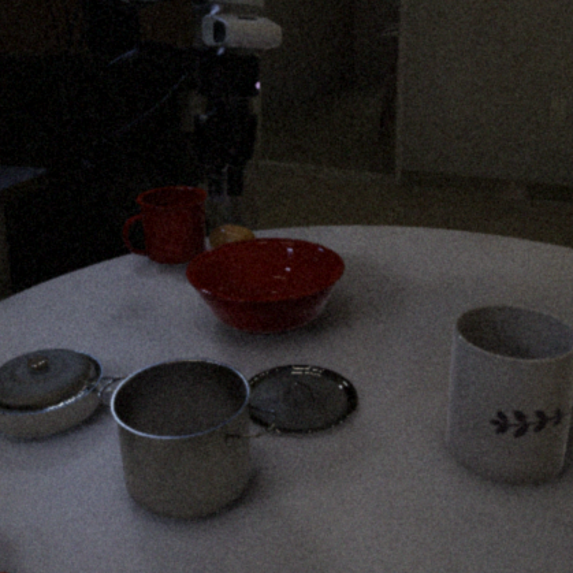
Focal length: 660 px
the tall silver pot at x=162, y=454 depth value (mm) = 420
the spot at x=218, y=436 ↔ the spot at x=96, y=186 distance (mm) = 1511
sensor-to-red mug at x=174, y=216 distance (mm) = 806
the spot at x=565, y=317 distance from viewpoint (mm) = 688
